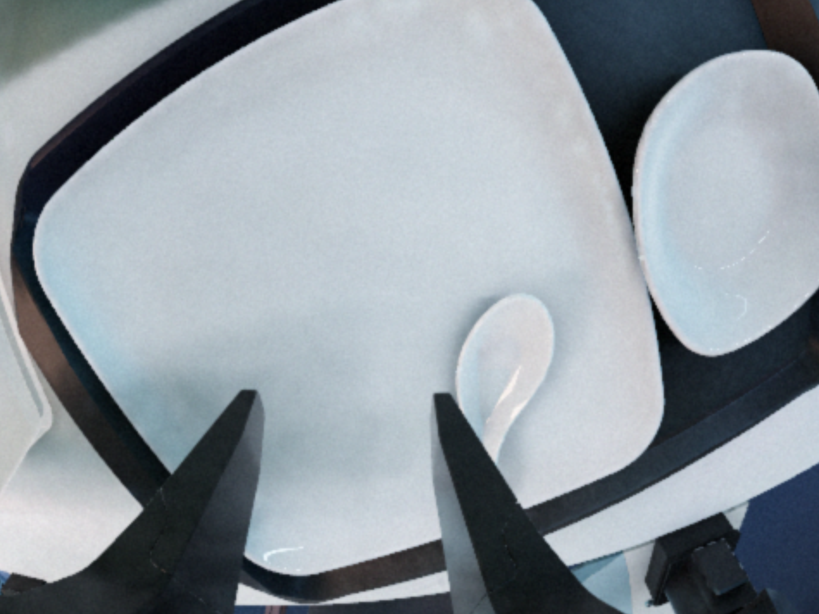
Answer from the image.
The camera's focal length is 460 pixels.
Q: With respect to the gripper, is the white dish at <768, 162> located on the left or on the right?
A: right
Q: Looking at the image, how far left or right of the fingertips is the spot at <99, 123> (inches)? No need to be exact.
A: left by 4 inches
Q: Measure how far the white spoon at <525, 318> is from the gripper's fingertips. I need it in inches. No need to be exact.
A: 4 inches
